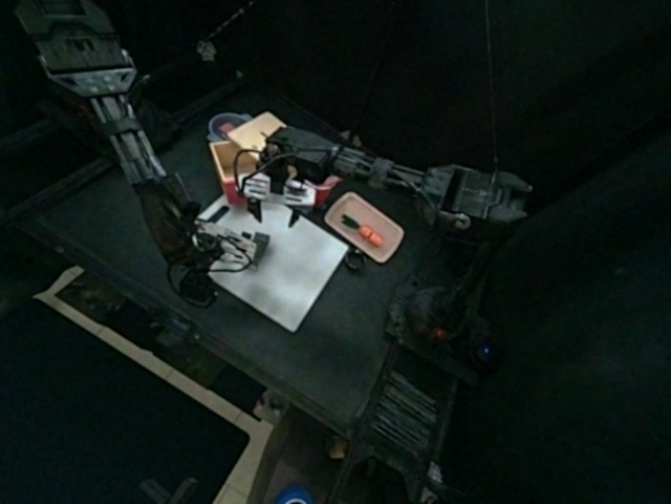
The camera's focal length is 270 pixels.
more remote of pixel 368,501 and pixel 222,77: Pixel 222,77
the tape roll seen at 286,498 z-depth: 0.61 meters
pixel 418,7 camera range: 0.59 meters
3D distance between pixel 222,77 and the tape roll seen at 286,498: 1.24 meters
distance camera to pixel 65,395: 1.07 meters
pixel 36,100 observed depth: 0.70 meters
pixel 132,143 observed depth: 0.39 meters
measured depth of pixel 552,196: 0.71 meters
